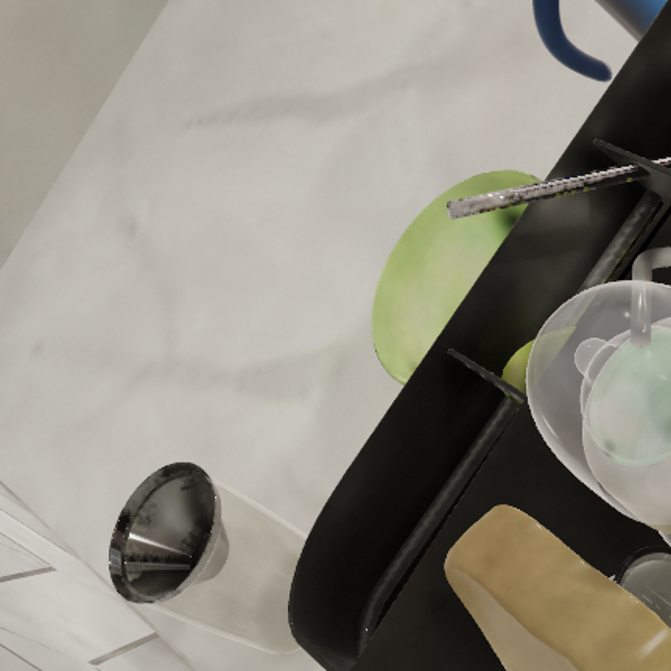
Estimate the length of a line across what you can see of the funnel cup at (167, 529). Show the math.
Actual size ≈ 6.5 cm
Opposite edges: (132, 602), (199, 467)
Size in the image = √((199 − 132)² + (602 − 467)²) = 151 px
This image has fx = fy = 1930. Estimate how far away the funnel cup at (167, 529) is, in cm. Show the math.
Depth = focal length × actual size ÷ size in the image = 1930 × 6.5 ÷ 151 = 83.1 cm
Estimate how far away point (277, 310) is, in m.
0.98
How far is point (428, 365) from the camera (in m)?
0.65
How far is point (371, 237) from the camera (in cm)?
95.4
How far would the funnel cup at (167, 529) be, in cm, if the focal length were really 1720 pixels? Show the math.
Depth = focal length × actual size ÷ size in the image = 1720 × 6.5 ÷ 151 = 74.0 cm
